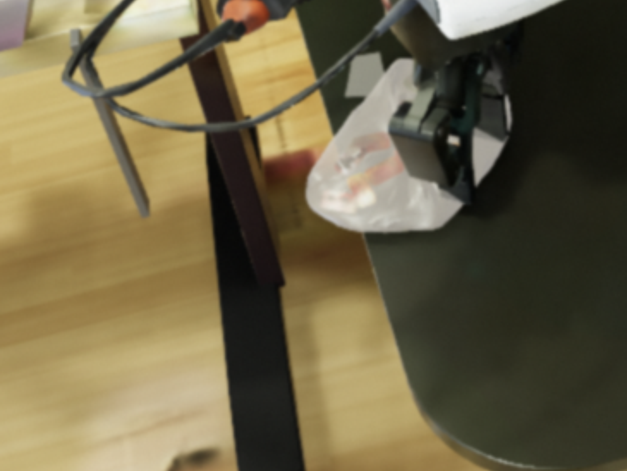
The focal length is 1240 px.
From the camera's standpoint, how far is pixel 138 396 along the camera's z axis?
1566mm

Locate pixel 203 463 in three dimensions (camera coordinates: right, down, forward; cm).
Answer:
(-13.1, 27.0, 148.8)

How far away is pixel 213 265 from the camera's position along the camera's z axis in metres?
1.681

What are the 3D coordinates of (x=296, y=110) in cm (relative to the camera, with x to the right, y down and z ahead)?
(-2.6, -18.6, 184.7)

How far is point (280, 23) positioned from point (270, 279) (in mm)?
641

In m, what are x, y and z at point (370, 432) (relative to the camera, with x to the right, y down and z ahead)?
(0.067, 0.231, 1.477)

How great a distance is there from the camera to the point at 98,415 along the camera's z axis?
61.33 inches

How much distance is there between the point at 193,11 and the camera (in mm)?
849

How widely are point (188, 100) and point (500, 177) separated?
1193 millimetres

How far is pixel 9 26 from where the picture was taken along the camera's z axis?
0.832m

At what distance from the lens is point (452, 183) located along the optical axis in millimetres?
693

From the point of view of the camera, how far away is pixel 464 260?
0.728 m

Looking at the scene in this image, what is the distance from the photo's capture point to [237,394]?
1391 millimetres

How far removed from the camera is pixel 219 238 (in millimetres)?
1542
